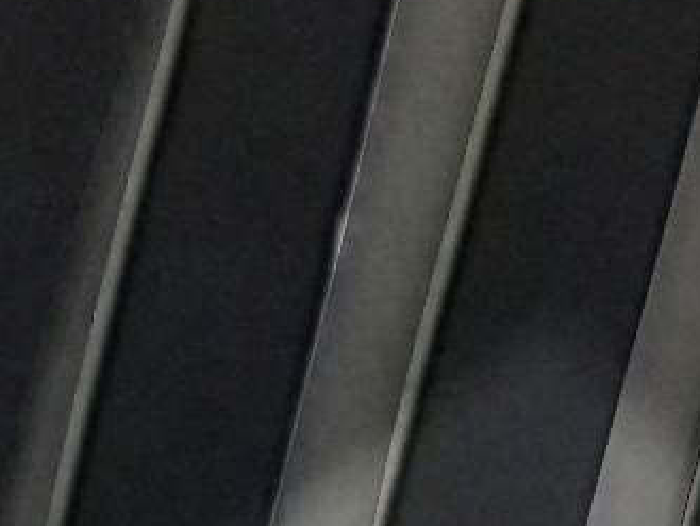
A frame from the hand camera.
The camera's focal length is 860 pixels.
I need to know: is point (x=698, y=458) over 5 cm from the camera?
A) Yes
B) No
A

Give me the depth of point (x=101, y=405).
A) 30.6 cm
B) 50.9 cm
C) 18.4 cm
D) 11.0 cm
D

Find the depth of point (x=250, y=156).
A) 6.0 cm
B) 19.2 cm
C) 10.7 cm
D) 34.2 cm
C

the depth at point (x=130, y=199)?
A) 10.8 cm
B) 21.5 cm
A

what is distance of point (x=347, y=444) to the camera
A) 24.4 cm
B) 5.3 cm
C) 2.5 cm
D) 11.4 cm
D

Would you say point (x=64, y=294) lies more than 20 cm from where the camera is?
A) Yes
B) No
B

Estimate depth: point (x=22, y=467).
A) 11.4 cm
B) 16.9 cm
A

